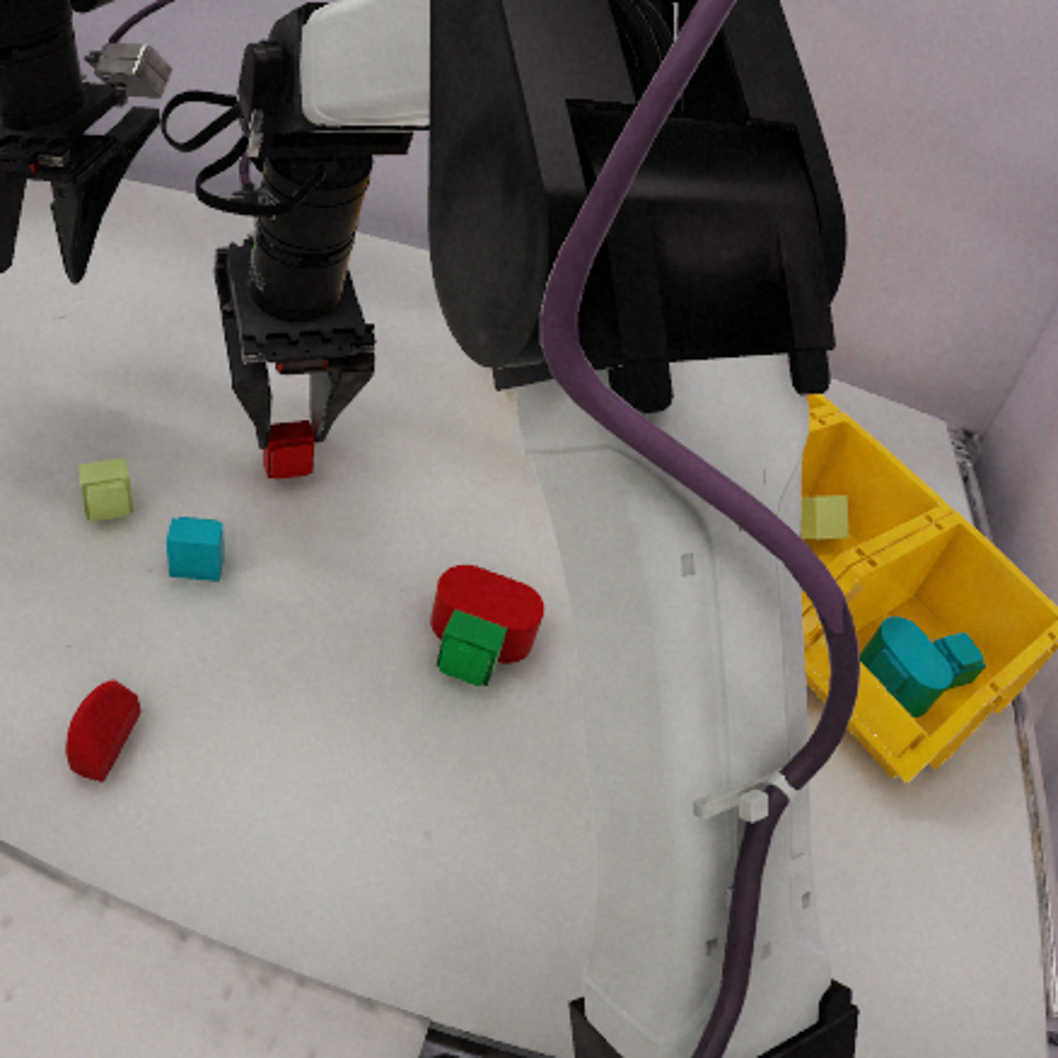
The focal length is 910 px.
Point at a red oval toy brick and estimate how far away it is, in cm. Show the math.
Position in the image: (513, 600)
Edges: (435, 592), (536, 632)
Apparent size = sqrt((536 - 435)**2 + (632 - 592)**2) = 109 px
Real size ~ 6.2 cm
Depth = focal length * real size / apparent size = 910 * 6.2 / 109 = 51.8 cm
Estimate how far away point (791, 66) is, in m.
0.210
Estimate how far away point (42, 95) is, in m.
0.451
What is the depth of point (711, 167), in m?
0.195
